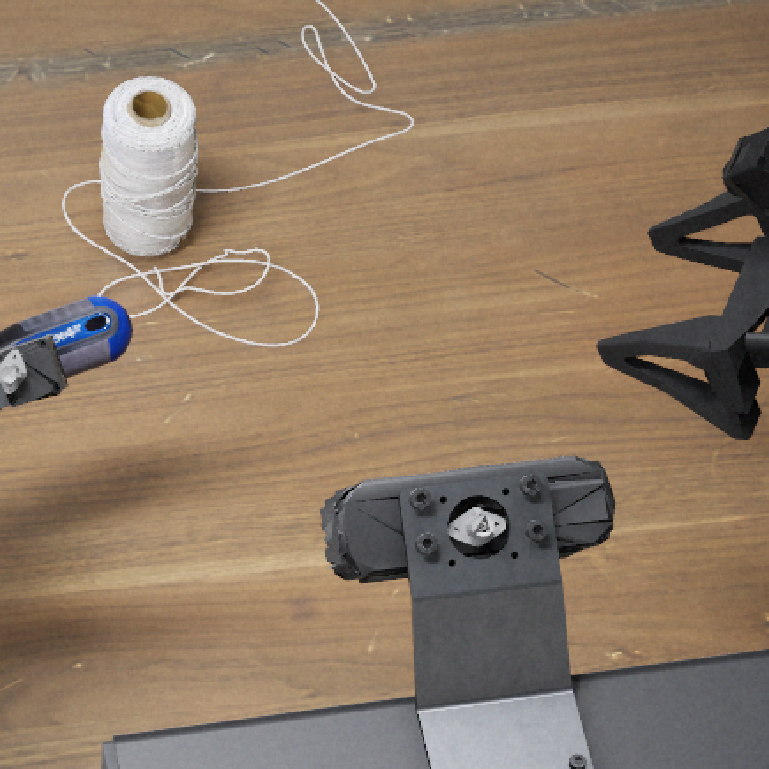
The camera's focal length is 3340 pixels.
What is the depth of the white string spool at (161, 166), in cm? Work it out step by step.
True size ≈ 5.3 cm
Endpoints: (99, 166), (195, 166)
Apparent size = 195 - 99 = 96 px
Depth = focal length · true size / apparent size = 3340 · 5.3 / 96 = 184.4 cm
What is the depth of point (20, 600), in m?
1.730
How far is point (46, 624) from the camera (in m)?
1.722
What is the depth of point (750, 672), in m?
1.116
